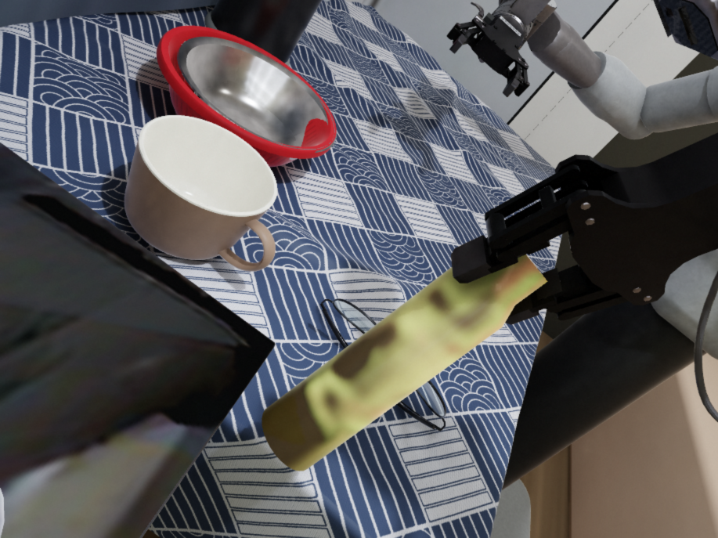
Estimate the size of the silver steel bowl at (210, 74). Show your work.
Real size ≈ 15.2 cm
Opposite edges: (180, 45), (306, 124)
Size in pixels = √((306 - 180)² + (124 - 45)²) = 149 px
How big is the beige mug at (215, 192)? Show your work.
Real size ≈ 9.9 cm
Opposite edges: (128, 175), (272, 204)
Size in pixels = √((272 - 128)² + (204 - 175)²) = 147 px
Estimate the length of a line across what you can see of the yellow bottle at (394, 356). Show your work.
Real size ≈ 16.4 cm
Opposite edges: (270, 447), (530, 258)
Size in pixels = √((530 - 270)² + (447 - 258)²) = 321 px
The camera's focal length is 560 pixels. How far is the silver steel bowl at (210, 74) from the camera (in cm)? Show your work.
Depth = focal length · real size / size in pixels = 560 · 15.2 / 149 = 57.1 cm
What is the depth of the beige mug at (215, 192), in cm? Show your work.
Depth = focal length · real size / size in pixels = 560 · 9.9 / 147 = 37.7 cm
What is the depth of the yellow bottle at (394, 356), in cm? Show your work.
Depth = focal length · real size / size in pixels = 560 · 16.4 / 321 = 28.6 cm
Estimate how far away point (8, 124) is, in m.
0.41
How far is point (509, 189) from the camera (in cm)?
97.6
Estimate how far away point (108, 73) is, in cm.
52.3
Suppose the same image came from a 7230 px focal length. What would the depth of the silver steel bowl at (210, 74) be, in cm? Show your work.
Depth = focal length · real size / size in pixels = 7230 · 15.2 / 149 = 737.6 cm
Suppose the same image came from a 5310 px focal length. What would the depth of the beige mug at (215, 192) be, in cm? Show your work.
Depth = focal length · real size / size in pixels = 5310 · 9.9 / 147 = 357.6 cm
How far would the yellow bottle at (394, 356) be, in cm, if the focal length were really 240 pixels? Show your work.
Depth = focal length · real size / size in pixels = 240 · 16.4 / 321 = 12.3 cm
